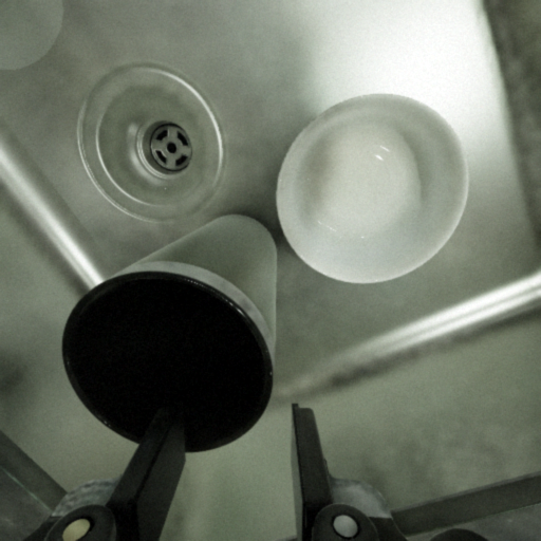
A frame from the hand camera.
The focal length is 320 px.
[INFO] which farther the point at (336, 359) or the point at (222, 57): the point at (336, 359)
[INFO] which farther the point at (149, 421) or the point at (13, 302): the point at (13, 302)
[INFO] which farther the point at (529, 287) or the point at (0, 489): the point at (529, 287)
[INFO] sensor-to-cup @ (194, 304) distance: 9.5 inches
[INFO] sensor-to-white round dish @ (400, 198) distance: 9.8 inches
